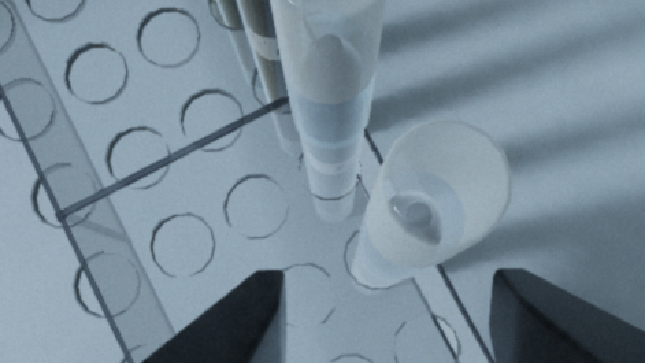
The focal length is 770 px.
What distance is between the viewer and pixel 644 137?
19.2 cm

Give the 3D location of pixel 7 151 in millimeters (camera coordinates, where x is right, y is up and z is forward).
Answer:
(-79, 8, 196)

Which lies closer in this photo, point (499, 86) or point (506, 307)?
point (506, 307)

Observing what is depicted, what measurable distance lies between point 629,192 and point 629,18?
0.045m

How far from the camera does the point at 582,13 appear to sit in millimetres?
199

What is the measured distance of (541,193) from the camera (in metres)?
0.191

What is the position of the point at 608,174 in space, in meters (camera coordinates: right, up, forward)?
(0.071, 0.002, 0.191)

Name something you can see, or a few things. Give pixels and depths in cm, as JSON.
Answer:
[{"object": "pen", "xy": [412, 221], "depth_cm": 5.6}]

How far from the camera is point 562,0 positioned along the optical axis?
0.654 feet

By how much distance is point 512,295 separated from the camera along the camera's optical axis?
0.098 m

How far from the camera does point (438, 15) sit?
0.199m

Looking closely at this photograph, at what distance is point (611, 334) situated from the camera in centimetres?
8.3

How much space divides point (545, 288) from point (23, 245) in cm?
13.8

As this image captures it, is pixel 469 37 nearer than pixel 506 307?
No

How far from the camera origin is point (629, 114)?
194 mm

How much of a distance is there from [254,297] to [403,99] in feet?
0.360

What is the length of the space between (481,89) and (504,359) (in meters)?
0.105
